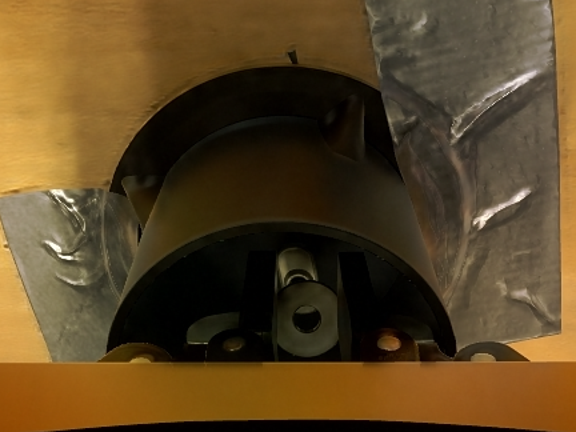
| pixel (180, 126) depth | 22.0 centimetres. |
| distance pixel (180, 126) to pixel (136, 102) | 1.4 centimetres. |
| closer to camera (pixel (136, 102) vs pixel (192, 427)) | Pixel (192, 427). |
| measured depth of pixel (563, 224) | 23.7 centimetres. |
| farther one between pixel (68, 338) and pixel (472, 28) | Pixel (68, 338). |
| pixel (8, 220) depth (from camera) | 23.8 centimetres. |
| pixel (472, 28) distance from pixel (8, 220) | 14.5 centimetres. |
